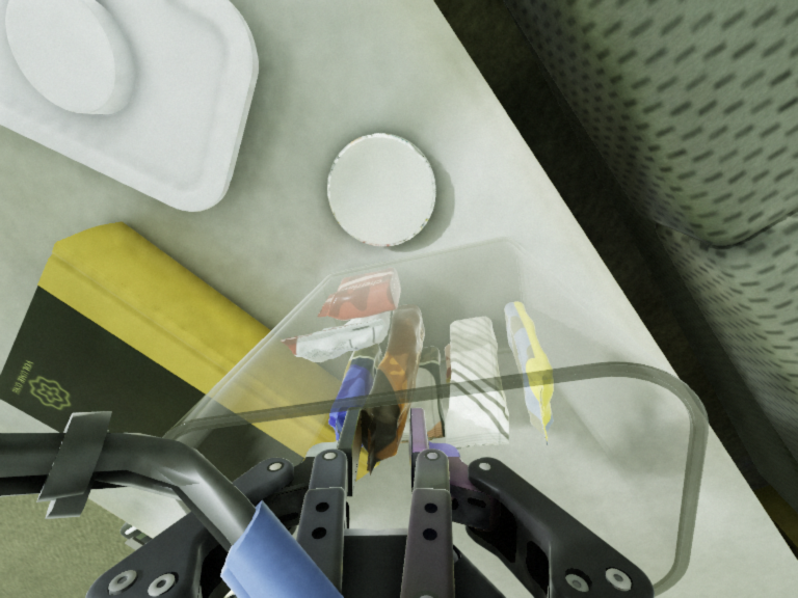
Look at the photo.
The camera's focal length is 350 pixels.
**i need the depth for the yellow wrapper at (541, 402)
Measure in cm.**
I'd estimate 16.2 cm.

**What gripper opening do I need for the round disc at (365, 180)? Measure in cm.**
I'd put it at 6.3 cm.

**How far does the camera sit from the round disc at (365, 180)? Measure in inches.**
It's about 8.0 in away.

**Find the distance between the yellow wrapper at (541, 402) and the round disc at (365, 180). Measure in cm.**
About 15.0 cm apart.

